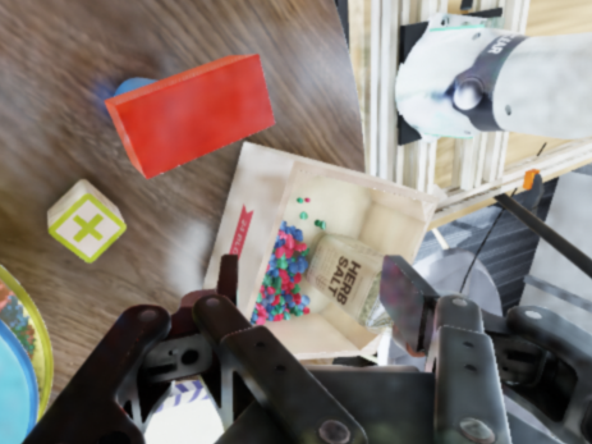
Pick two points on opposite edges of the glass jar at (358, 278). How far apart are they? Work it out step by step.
Actual span ≈ 5.1 cm
Edges: (337, 305), (380, 253)
Apparent span = sqrt((380 - 337)^2 + (305 - 253)^2) = 67 px
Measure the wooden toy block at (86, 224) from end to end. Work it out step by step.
Actual span ≈ 3.8 cm
Edges: (60, 198), (108, 246)
Apparent span = sqrt((108 - 60)^2 + (246 - 198)^2) = 68 px
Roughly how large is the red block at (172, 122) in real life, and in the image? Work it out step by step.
Actual span ≈ 6.2 cm
Edges: (121, 141), (267, 89)
Apparent span = sqrt((267 - 121)^2 + (141 - 89)^2) = 155 px
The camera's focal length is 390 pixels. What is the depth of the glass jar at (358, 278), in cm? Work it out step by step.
Depth = focal length * actual span / apparent span = 390 * 5.1 / 67 = 29.7 cm
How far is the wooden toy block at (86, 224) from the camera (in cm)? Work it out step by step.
Depth = focal length * actual span / apparent span = 390 * 3.8 / 68 = 21.8 cm
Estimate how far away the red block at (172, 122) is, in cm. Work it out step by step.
Depth = focal length * actual span / apparent span = 390 * 6.2 / 155 = 15.6 cm
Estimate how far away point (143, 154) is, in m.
0.148
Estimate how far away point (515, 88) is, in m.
0.444
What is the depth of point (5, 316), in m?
0.203
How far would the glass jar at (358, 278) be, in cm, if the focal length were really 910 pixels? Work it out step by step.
Depth = focal length * actual span / apparent span = 910 * 5.1 / 67 = 69.3 cm
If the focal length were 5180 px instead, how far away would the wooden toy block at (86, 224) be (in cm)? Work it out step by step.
Depth = focal length * actual span / apparent span = 5180 * 3.8 / 68 = 289.5 cm
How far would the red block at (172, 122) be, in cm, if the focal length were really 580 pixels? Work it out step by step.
Depth = focal length * actual span / apparent span = 580 * 6.2 / 155 = 23.2 cm
